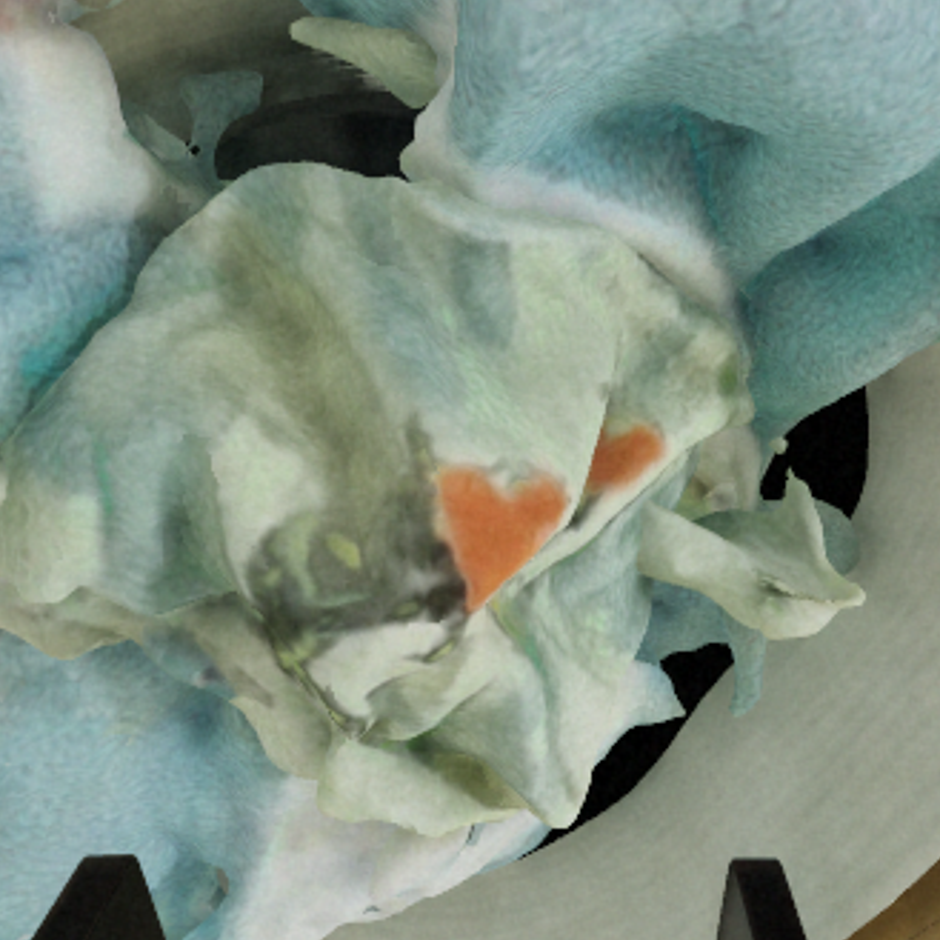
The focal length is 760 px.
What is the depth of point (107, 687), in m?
0.225
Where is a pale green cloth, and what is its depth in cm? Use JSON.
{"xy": [244, 475], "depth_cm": 15.4}
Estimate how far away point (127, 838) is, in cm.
24.4
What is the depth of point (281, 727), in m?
0.197
